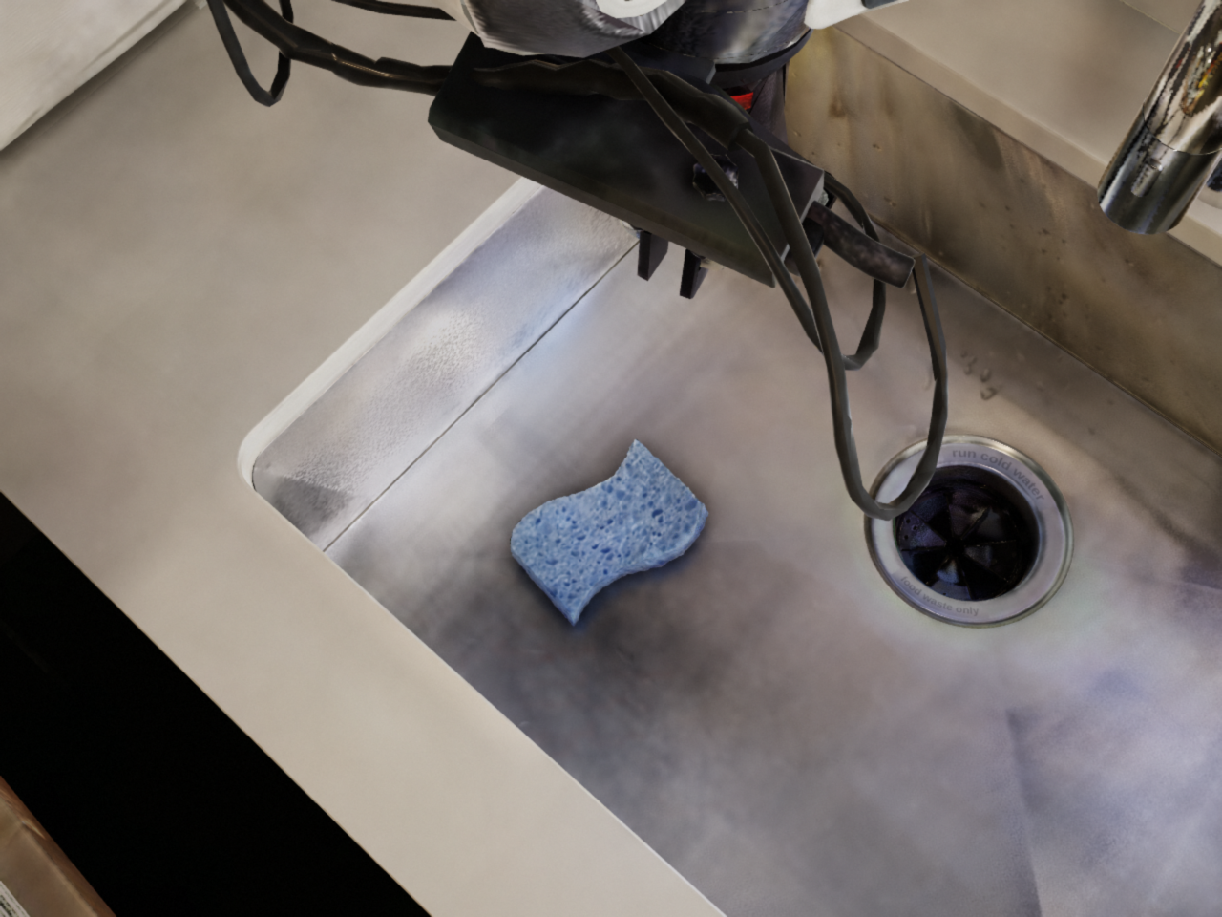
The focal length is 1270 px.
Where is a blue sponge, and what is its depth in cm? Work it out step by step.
Position in the image: (602, 549)
Edge pixels: (534, 581), (681, 481)
Size in pixels = √((681 - 534)² + (581 - 481)²) = 178 px
Real size ≈ 10.6 cm
Distance from the camera = focal length × real size / size in pixels = 1270 × 10.6 / 178 = 75.6 cm
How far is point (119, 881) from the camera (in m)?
1.371
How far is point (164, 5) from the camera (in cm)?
71.8
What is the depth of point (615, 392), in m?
0.811
